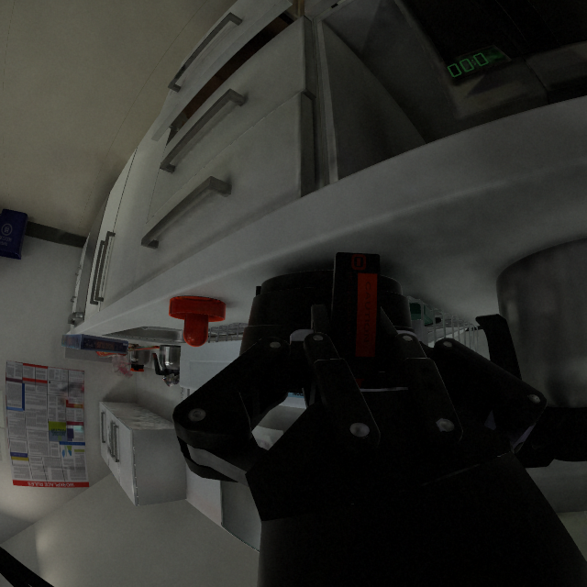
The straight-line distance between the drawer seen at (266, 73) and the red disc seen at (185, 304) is 33.6 centimetres.
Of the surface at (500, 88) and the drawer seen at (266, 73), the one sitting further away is the drawer seen at (266, 73).
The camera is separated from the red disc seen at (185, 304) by 33.8 centimetres.
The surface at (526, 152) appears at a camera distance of 10.2 centimetres.
